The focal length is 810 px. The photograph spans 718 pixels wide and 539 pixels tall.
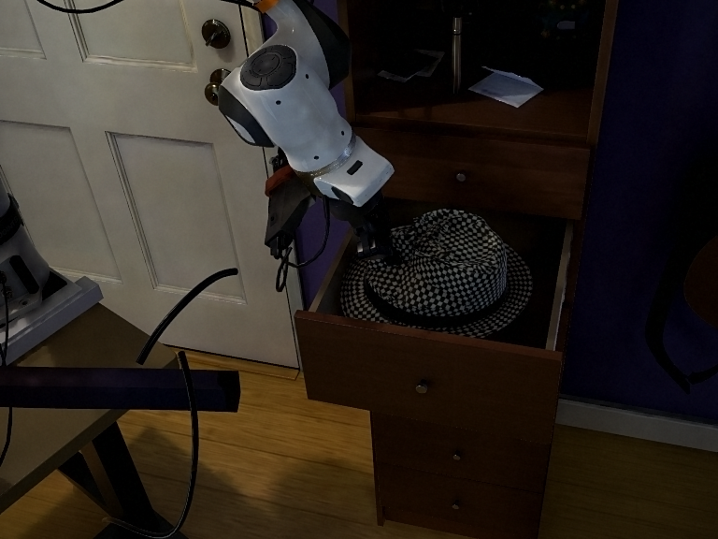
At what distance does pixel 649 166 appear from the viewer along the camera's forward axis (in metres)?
1.591

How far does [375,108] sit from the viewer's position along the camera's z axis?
1229mm

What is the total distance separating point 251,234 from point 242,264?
4.48 inches

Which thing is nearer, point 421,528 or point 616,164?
point 616,164

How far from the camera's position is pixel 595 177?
1.641m

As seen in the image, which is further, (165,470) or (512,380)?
(165,470)

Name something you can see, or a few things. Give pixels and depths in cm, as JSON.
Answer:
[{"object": "folded card", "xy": [511, 94], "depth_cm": 123.1}, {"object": "cabinet top drawer", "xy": [547, 190], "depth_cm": 118.7}, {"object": "acoustic guitar", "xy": [703, 248], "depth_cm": 146.1}, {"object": "thin metallic cylinder", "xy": [457, 22], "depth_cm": 116.8}, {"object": "cabinet bottom drawer", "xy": [450, 494], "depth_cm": 176.3}]

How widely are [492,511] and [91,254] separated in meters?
1.280

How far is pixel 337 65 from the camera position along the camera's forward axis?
3.298ft

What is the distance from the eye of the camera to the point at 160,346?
1237mm

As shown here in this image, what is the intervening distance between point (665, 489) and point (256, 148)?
126.2 cm

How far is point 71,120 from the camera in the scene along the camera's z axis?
194.2 centimetres

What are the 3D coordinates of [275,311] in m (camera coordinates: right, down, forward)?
(-0.224, 0.111, 2.182)

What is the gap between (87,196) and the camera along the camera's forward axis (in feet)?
6.948

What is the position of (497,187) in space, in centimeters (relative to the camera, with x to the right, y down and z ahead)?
(20.6, -12.1, 120.9)

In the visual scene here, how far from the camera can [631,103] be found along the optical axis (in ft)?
4.976

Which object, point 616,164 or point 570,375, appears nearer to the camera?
point 616,164

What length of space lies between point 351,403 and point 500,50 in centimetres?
62.7
